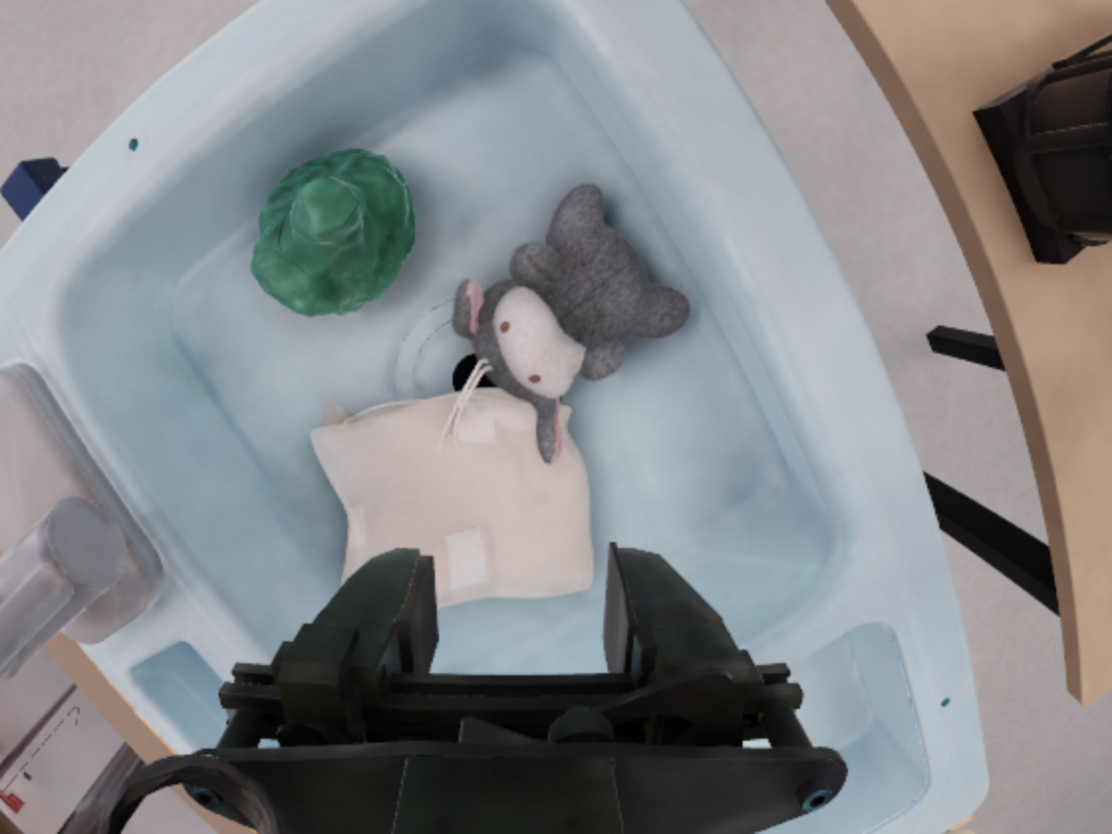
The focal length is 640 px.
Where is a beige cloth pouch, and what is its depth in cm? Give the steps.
Position in the image: (483, 499)
Endpoints: (343, 507), (589, 488)
Apparent span = sqrt((589 - 343)^2 + (507 - 488)^2) = 247 px
Actual span ≈ 8.2 cm
Depth = focal length * actual span / apparent span = 640 * 8.2 / 247 = 21.2 cm
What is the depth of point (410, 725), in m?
0.10
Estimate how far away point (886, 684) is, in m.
0.21
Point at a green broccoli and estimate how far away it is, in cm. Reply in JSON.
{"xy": [358, 239], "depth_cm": 16.4}
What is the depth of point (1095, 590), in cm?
30.7
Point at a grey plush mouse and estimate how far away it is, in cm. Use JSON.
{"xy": [511, 326], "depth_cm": 17.8}
